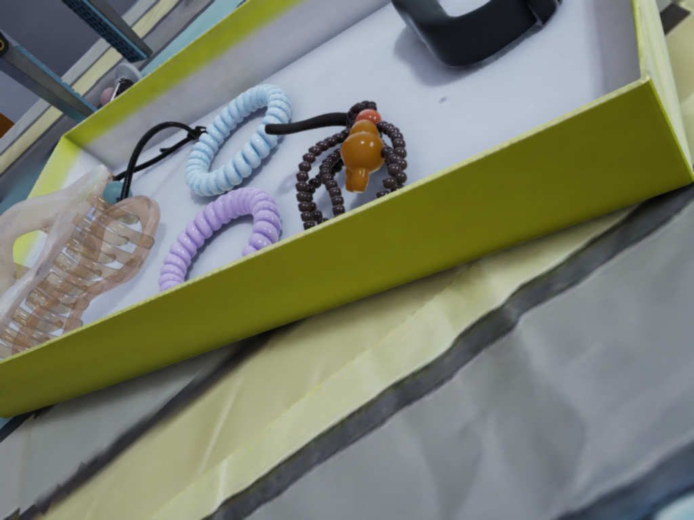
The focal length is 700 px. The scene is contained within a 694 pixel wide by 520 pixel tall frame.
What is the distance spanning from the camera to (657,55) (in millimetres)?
146

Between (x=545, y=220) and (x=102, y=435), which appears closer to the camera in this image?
(x=545, y=220)

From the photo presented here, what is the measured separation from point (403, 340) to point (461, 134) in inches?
2.66

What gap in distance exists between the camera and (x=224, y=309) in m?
0.205

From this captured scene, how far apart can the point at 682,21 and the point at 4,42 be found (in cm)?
33.9

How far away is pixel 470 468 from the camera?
0.477ft

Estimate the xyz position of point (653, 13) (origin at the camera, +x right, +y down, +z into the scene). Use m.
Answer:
(0.072, -0.058, 0.165)

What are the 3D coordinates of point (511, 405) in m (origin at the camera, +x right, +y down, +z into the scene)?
(0.034, 0.031, 0.147)

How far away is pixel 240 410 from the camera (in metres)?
0.204

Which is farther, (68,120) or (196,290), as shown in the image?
(68,120)

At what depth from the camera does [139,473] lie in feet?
0.713

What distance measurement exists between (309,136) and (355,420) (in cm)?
12.8

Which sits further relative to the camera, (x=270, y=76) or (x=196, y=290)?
(x=270, y=76)

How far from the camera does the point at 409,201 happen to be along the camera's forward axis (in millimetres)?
158

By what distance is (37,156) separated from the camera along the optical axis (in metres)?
0.517

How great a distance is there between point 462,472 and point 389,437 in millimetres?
23

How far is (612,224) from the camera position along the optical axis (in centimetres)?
15.8
